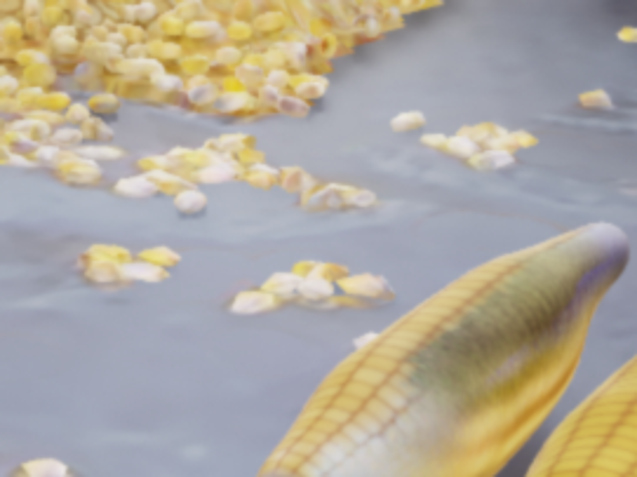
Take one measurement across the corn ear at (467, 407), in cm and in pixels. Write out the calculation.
True size ≈ 4.0 cm
Edge pixels: (387, 327), (514, 454)
Size in pixels = √((514 - 387)² + (454 - 327)²) = 180 px
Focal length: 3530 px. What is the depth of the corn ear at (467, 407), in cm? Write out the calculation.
Depth = focal length × true size / size in pixels = 3530 × 4.0 / 180 = 78.4 cm
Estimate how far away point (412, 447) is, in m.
0.74
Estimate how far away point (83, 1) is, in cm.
107.1
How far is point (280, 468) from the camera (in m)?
0.73
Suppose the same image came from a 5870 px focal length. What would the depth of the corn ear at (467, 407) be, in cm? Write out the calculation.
Depth = focal length × true size / size in pixels = 5870 × 4.0 / 180 = 130.4 cm
